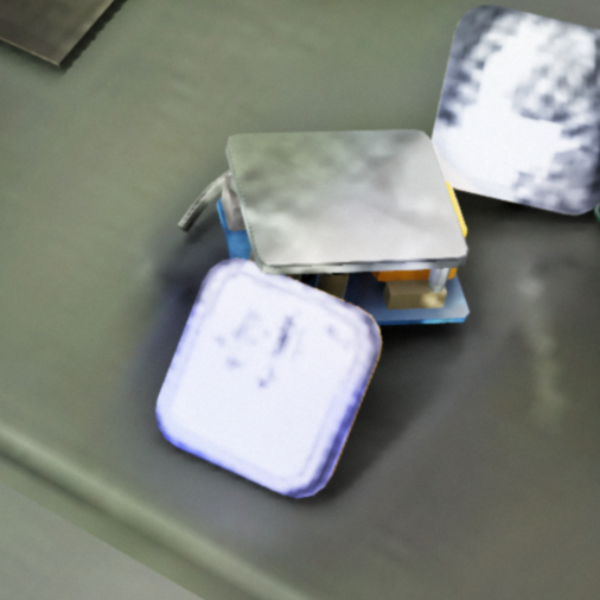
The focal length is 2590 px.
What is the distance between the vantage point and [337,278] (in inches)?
20.50

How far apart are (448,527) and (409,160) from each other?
0.079 metres

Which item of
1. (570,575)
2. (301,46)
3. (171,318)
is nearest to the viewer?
(570,575)

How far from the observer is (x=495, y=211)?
0.558 meters

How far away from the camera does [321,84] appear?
0.579 m

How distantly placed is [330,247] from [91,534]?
7.4cm

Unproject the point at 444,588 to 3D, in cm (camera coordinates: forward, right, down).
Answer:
(50.1, 2.8, 5.6)

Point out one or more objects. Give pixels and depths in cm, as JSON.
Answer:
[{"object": "electronic module", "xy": [291, 274], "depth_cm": 51.9}]

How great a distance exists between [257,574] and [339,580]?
0.052ft

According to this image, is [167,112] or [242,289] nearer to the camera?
[242,289]

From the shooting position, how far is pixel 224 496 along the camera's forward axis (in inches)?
20.22

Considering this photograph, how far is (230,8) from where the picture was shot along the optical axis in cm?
59.3

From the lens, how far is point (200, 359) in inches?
20.35

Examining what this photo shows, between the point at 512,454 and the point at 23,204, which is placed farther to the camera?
the point at 23,204

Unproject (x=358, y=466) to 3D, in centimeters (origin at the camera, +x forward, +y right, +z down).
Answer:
(51.8, 1.2, 3.3)

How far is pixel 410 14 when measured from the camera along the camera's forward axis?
59.2 centimetres

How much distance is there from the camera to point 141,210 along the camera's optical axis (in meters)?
0.557

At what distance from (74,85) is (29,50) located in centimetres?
1.3
